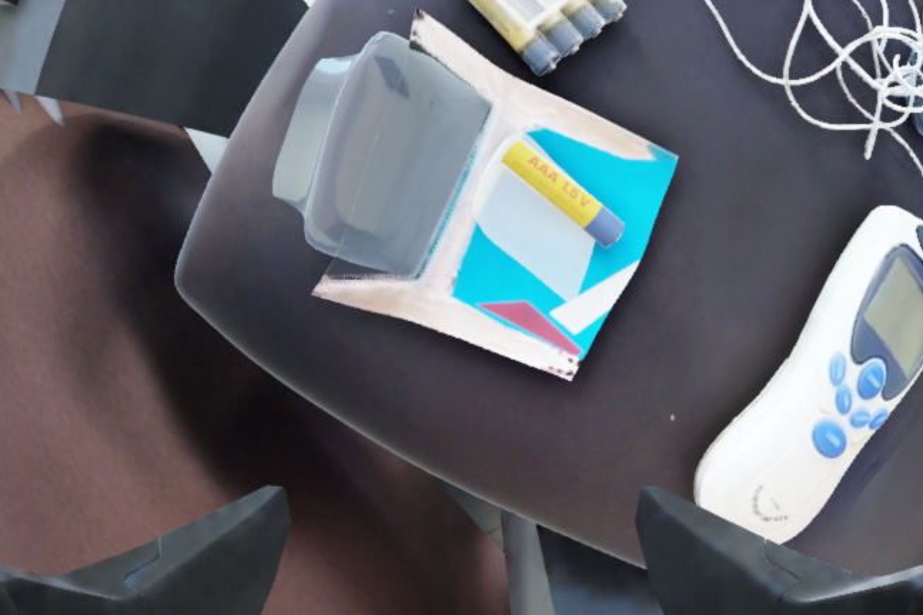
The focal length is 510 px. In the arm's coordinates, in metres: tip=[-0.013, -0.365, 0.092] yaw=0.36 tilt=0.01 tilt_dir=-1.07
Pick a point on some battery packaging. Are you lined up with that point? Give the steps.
Battery packaging: pixel (510, 217)
Spot straight below the gripper: (463, 396)
Error right in the image ≈ 0.015 m
Error up in the image ≈ 0.063 m
Image right, in the arm's axes = (cos(yaw), sin(yaw)) = (cos(0.36), sin(0.36)) = (0.936, 0.352)
Image up, in the arm's axes = (-sin(yaw), cos(yaw)) = (-0.352, 0.936)
Move = error right × image right + error up × image up = 0.015 × (0.936, 0.352) + 0.063 × (-0.352, 0.936) = (-0.008, 0.064) m
New position = tip + move = (-0.013, -0.365) + (-0.008, 0.064) = (-0.021, -0.301) m
Length of the move = √((-0.008)² + 0.064²) = 0.064 m
Lined up (within 0.02 m)? 0.064 ≥ 0.02, so no
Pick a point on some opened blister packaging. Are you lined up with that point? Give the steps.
Opened blister packaging: pixel (393, 107)
Spot straight below the gripper: (463, 396)
Error right in the image ≈ -0.018 m
Error up in the image ≈ 0.092 m
Image right, in the arm's axes = (cos(yaw), sin(yaw)) = (cos(0.36), sin(0.36)) = (0.936, 0.352)
Image up, in the arm's axes = (-sin(yaw), cos(yaw)) = (-0.352, 0.936)
Move = error right × image right + error up × image up = -0.018 × (0.936, 0.352) + 0.092 × (-0.352, 0.936) = (-0.049, 0.080) m
New position = tip + move = (-0.013, -0.365) + (-0.049, 0.080) = (-0.062, -0.285) m
Length of the move = √((-0.049)² + 0.080²) = 0.094 m
Lined up (within 0.02 m)? 0.094 ≥ 0.02, so no
